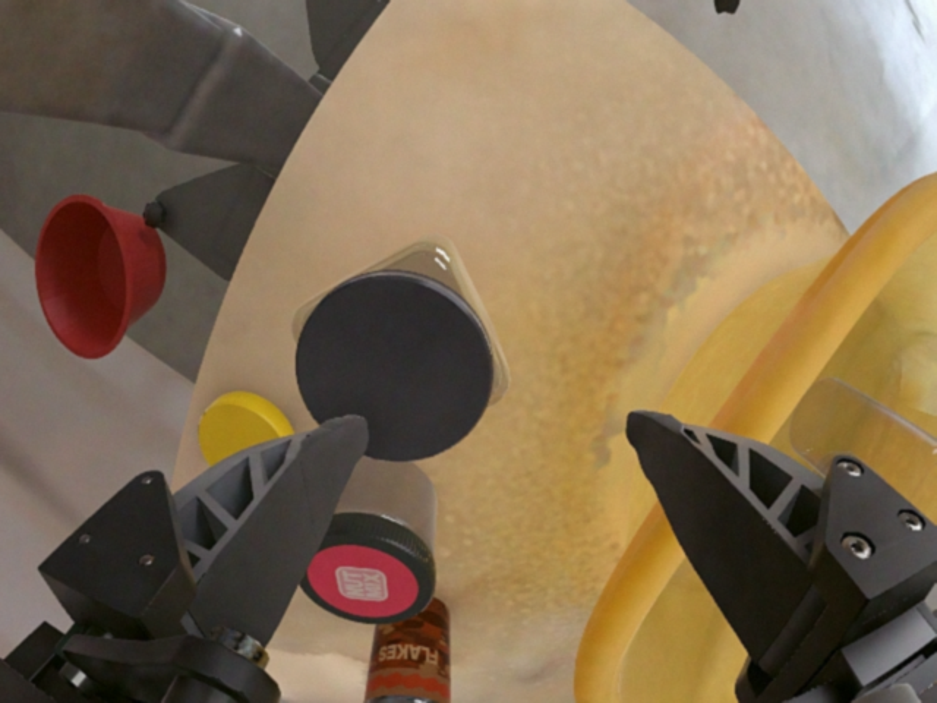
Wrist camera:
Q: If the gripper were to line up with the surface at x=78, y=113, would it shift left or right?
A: left
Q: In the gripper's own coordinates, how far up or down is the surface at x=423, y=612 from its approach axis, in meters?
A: down by 0.225
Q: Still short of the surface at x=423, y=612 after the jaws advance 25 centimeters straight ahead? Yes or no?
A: No
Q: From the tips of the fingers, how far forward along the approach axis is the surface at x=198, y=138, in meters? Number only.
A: 0.207
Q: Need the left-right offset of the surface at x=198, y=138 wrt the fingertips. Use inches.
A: left by 9.6
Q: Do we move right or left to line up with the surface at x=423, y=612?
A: left
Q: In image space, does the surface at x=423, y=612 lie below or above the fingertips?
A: Below
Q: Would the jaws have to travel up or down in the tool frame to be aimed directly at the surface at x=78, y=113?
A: up
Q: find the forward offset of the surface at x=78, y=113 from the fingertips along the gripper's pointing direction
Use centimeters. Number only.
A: 7.2
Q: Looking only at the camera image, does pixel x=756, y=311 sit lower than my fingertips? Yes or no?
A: No
